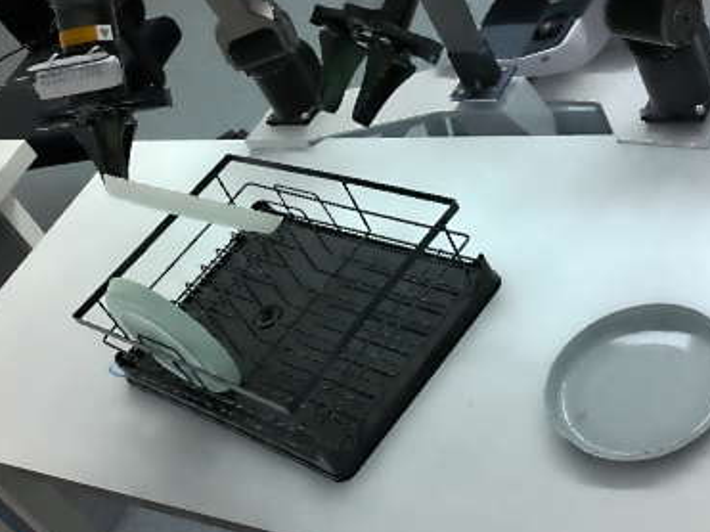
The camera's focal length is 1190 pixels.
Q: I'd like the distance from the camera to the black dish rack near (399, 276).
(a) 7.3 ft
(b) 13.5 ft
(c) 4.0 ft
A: c
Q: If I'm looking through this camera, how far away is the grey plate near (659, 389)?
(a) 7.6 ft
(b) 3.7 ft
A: b
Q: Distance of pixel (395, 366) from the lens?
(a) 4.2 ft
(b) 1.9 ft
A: a
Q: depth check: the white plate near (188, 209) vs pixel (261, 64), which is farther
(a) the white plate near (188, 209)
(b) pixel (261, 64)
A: b
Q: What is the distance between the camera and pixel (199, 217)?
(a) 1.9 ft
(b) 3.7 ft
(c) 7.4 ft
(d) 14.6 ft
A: b
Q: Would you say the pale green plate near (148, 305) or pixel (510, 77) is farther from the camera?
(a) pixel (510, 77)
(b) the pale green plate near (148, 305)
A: a
